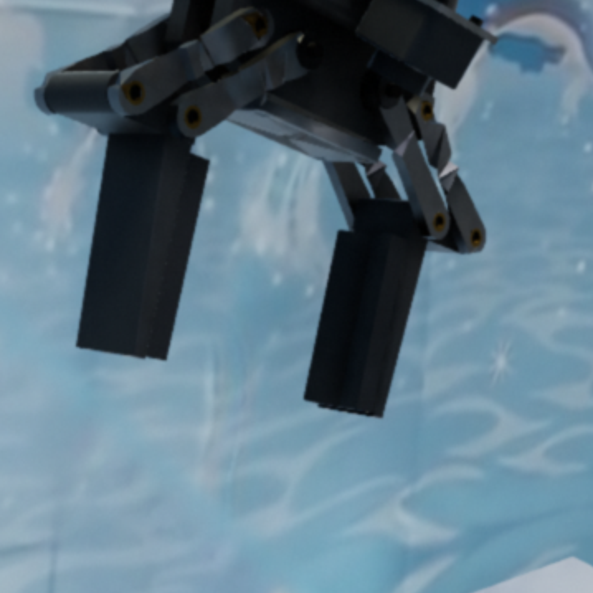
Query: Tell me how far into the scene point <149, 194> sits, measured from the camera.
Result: Around 387 mm
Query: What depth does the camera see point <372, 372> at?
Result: Around 454 mm
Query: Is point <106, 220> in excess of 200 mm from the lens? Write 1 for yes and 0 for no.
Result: 1
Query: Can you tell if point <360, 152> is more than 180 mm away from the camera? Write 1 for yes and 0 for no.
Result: 1
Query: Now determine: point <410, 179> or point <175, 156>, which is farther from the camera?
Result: Point <410, 179>
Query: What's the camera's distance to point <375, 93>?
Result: Around 436 mm
